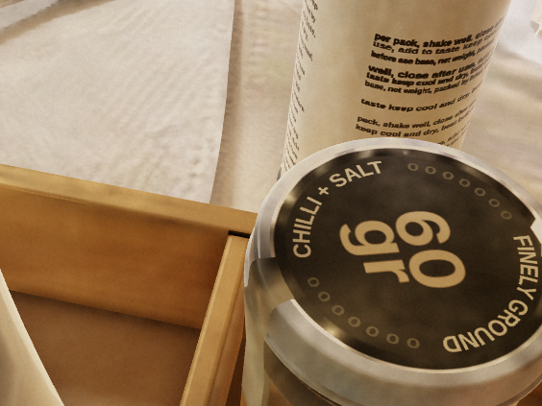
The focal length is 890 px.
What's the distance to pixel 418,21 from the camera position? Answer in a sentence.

I'd say 205 millimetres.

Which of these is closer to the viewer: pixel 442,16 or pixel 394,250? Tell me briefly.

Looks like pixel 394,250.

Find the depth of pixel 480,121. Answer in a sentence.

It's 313 millimetres away.

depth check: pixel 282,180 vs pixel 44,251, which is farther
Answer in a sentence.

That's pixel 44,251.

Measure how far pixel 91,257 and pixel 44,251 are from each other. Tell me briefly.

About 12 millimetres.

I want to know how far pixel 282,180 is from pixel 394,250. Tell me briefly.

Approximately 23 millimetres.

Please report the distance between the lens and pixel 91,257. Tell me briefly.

About 220 millimetres.

